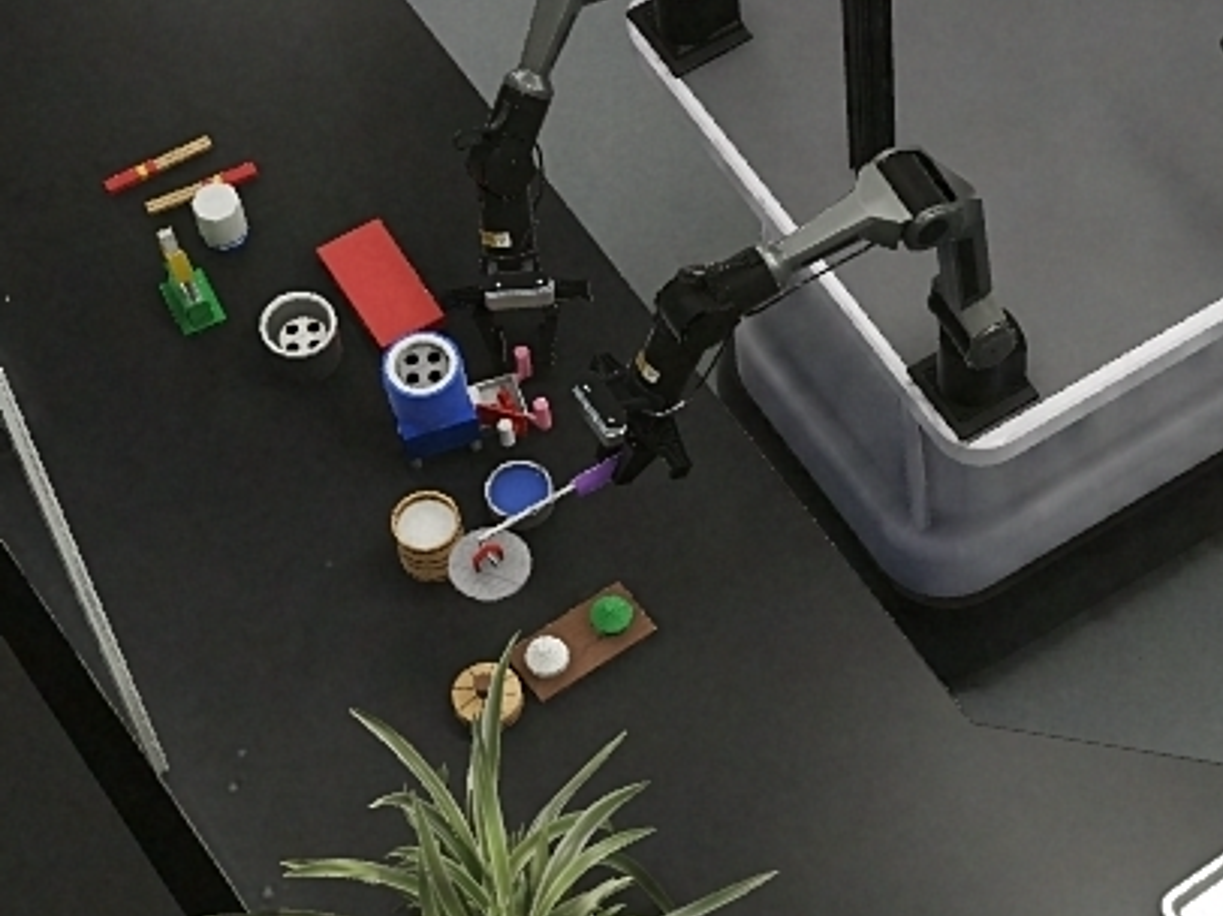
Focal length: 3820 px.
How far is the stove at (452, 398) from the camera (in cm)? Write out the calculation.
Physical size ≈ 13.1 cm
Edge pixels: (430, 331), (467, 442)
Size in pixels = √((467 - 430)² + (442 - 331)²) = 117 px
Depth = focal length × physical size / size in pixels = 3820 × 13.1 / 117 = 427.7 cm
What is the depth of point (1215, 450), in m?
4.893
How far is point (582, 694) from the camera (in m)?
4.099
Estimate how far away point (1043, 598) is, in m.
4.864
